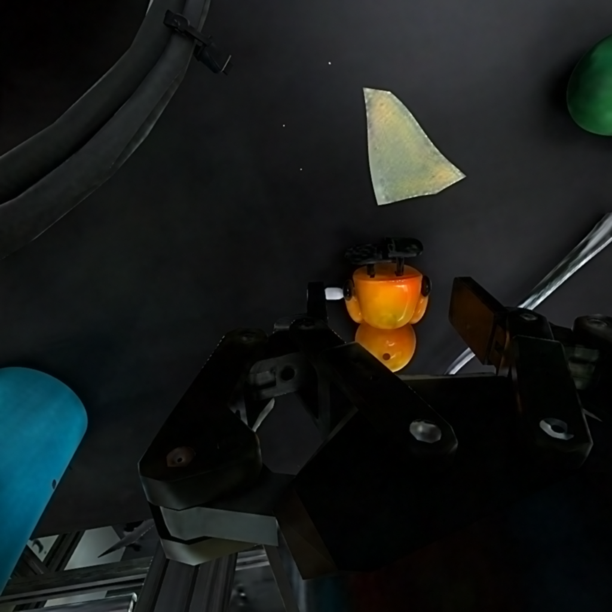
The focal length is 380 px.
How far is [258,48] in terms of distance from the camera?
0.149 metres

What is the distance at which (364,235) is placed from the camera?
0.595ft

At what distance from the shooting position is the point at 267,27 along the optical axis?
14.7 cm

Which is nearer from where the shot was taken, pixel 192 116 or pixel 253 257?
pixel 192 116

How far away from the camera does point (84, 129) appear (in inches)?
2.37

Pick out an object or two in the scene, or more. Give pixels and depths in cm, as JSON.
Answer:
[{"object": "orange toy", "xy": [376, 307], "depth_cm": 17.1}]

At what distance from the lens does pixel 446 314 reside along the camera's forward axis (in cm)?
19.9

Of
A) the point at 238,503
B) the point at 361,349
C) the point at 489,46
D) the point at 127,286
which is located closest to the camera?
the point at 238,503

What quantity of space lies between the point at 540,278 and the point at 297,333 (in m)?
0.142

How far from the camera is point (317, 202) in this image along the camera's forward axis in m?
0.175

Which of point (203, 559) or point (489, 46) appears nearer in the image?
point (203, 559)

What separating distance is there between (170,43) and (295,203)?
0.109m

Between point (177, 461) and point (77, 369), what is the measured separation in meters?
0.170

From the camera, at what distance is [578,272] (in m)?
0.190

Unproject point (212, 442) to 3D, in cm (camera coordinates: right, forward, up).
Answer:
(-1.9, 7.9, -2.8)

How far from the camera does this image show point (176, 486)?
0.072 metres

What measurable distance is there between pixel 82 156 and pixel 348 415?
7.8 centimetres

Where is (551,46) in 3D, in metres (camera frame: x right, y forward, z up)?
(0.096, 0.150, 0.102)
